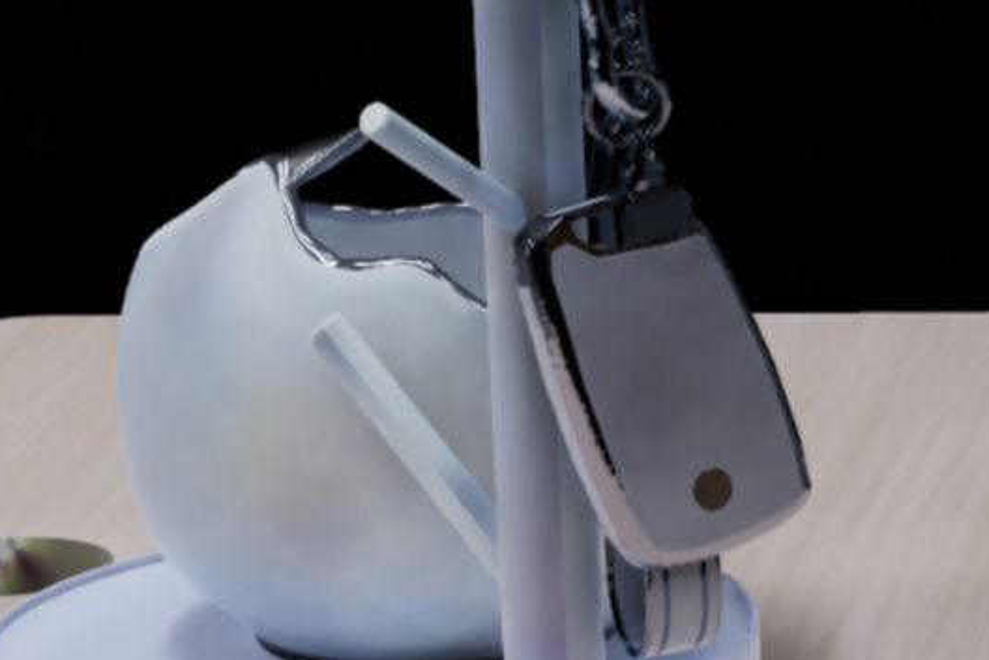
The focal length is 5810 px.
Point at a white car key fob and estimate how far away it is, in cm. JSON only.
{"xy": [634, 409], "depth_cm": 104.9}
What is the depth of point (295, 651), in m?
1.22
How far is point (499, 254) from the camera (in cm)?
106.1
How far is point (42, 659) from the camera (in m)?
1.24
